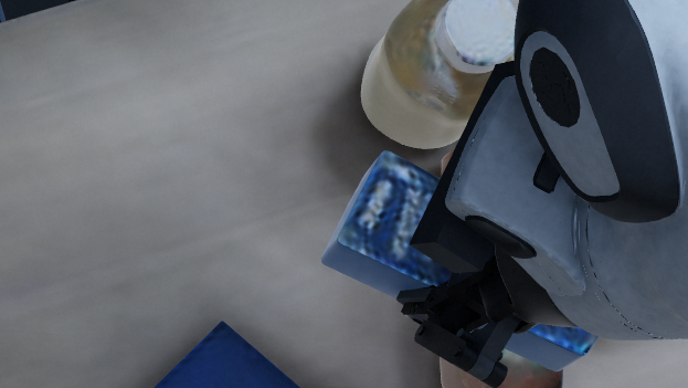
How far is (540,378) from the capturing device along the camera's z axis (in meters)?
1.365

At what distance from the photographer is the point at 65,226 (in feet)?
4.556

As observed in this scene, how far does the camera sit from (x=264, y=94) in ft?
4.664

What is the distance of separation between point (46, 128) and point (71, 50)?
45 mm

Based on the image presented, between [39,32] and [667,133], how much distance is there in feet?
1.701

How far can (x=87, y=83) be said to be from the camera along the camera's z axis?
1.406 meters

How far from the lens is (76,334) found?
1378mm

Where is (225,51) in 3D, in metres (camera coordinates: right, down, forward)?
(-0.064, -0.078, 1.422)

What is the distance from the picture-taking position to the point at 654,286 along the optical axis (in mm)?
1032

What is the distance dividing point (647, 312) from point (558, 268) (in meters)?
0.043

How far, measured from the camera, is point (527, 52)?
1011 millimetres

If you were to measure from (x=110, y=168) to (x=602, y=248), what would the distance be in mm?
413

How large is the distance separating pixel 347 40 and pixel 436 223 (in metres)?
0.355

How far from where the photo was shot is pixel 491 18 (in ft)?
4.242

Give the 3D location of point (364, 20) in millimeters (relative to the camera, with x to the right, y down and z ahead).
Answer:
(12, -96, 1440)

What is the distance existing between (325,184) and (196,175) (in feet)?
0.231

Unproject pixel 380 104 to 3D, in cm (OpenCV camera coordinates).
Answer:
(1.9, -4.8, 138.7)

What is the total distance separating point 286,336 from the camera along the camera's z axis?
4.585 feet
